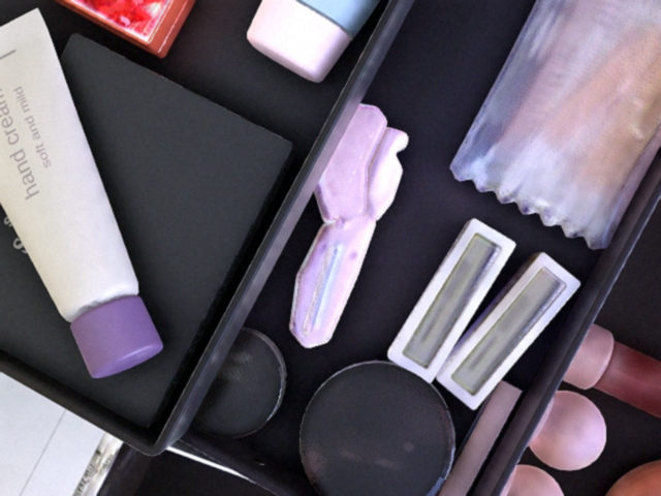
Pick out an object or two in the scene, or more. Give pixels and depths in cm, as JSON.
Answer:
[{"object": "small white box", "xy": [483, 246], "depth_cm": 30.3}, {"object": "dark round compact", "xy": [351, 420], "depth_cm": 30.2}, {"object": "white tube", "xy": [81, 227], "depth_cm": 26.5}]

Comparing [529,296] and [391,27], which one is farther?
[529,296]

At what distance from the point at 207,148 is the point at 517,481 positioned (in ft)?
0.738

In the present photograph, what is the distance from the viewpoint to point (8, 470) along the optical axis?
98.3 cm

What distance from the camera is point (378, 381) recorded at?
0.303m

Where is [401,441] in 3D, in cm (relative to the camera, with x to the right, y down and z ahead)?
(2.7, 7.5, 30.1)

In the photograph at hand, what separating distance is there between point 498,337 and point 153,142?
5.94 inches

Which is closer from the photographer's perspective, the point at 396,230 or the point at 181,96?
the point at 181,96

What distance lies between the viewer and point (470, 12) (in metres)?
0.324

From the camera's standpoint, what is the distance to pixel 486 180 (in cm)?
31.0

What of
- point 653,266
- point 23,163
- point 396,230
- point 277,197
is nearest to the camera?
point 23,163

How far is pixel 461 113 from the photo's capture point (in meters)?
0.324

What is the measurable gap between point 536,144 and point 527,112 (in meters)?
0.014

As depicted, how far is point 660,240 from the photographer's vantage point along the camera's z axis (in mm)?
411

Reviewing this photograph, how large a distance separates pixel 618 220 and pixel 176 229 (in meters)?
0.172

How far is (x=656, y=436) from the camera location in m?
0.408

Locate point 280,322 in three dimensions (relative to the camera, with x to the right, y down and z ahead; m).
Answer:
(-0.021, 0.032, 0.327)

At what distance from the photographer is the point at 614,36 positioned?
11.98 inches
